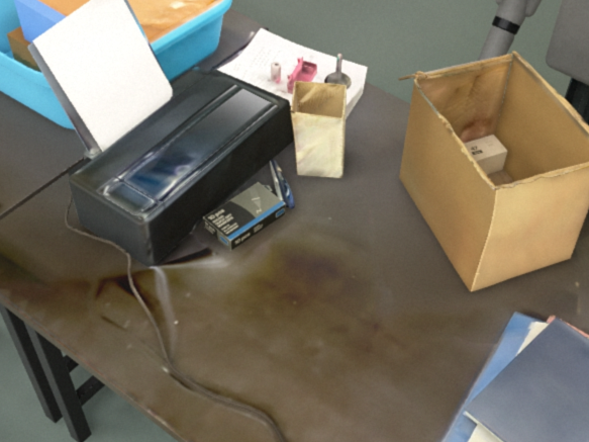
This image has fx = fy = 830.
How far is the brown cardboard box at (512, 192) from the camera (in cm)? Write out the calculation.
Physical size ≈ 39.8 cm
Edge pixels: (468, 62), (539, 268)
Size in pixels = √((539 - 468)² + (268 - 62)²) = 218 px
Distance from the camera = focal length × physical size / size in pixels = 830 × 39.8 / 218 = 151.5 cm
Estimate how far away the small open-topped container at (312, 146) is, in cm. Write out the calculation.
Physical size ≈ 18.2 cm
Edge pixels: (316, 175), (319, 83)
Size in pixels = √((319 - 316)² + (175 - 83)²) = 92 px
Distance from the camera = focal length × physical size / size in pixels = 830 × 18.2 / 92 = 164.2 cm
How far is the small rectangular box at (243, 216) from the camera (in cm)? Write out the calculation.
Physical size ≈ 14.2 cm
Edge pixels: (214, 236), (275, 195)
Size in pixels = √((275 - 214)² + (236 - 195)²) = 73 px
Distance from the camera = focal length × physical size / size in pixels = 830 × 14.2 / 73 = 161.5 cm
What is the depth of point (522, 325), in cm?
143.5
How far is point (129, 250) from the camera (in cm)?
148.7
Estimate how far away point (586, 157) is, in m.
1.422
